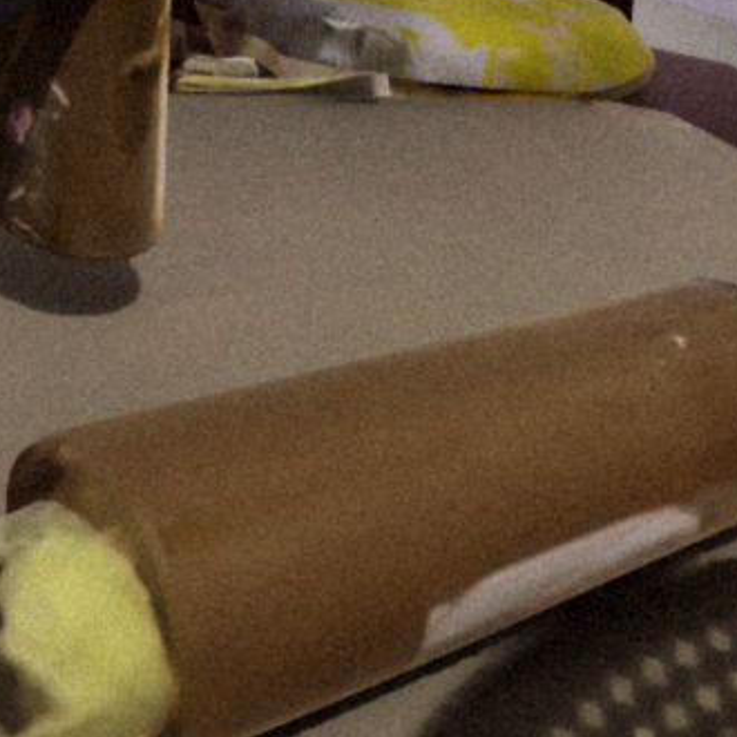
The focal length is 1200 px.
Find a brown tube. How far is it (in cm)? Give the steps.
Pixel: (653, 438)
Endpoints: (394, 352), (465, 645)
Span in the image = √((465 − 394)² + (645 − 352)²) = 301 px
True span ≈ 5.2 cm
Distance = focal length × true span ÷ span in the image = 1200 × 5.2 ÷ 301 = 20.7 cm
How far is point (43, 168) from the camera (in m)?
0.295
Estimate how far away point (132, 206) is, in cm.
30.1
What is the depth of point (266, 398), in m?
0.198
